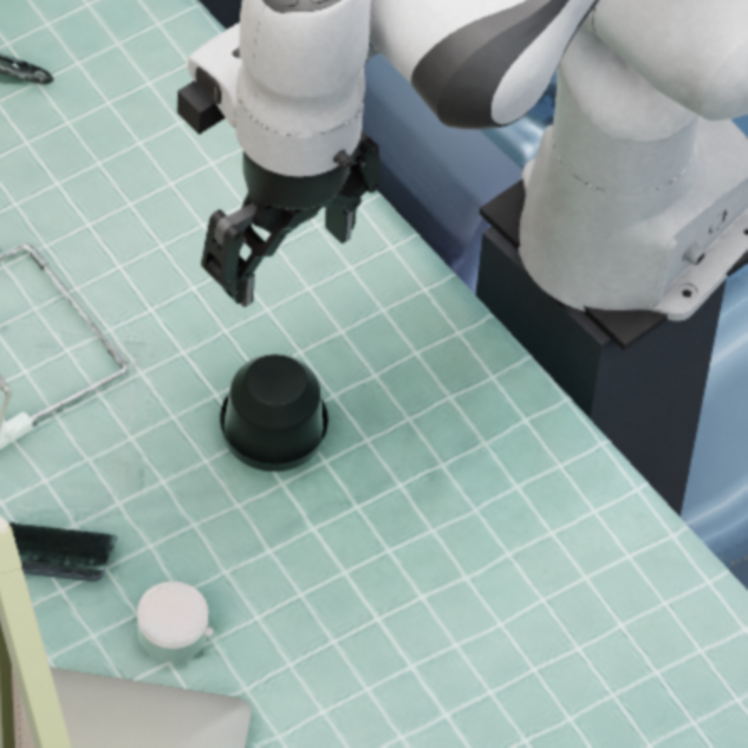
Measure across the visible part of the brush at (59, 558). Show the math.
Physical span: about 3.8 cm
Endpoints: (57, 578), (63, 528)
Span in the image = sqrt((63 - 57)^2 + (578 - 528)^2) = 50 px
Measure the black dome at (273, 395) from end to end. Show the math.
Physical span: about 8.4 cm
Endpoints: (273, 354), (273, 462)
Span in the image = 462 - 354 = 108 px
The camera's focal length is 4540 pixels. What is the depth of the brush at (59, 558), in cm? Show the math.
Depth = focal length * physical span / span in the image = 4540 * 3.8 / 50 = 345.0 cm
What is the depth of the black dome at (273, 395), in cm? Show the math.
Depth = focal length * physical span / span in the image = 4540 * 8.4 / 108 = 353.1 cm
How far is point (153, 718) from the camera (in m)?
3.345
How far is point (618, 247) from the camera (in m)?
3.515
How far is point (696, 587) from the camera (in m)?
3.427
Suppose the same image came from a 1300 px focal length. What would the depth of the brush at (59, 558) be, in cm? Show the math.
Depth = focal length * physical span / span in the image = 1300 * 3.8 / 50 = 98.8 cm
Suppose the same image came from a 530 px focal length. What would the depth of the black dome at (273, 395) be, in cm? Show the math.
Depth = focal length * physical span / span in the image = 530 * 8.4 / 108 = 41.2 cm
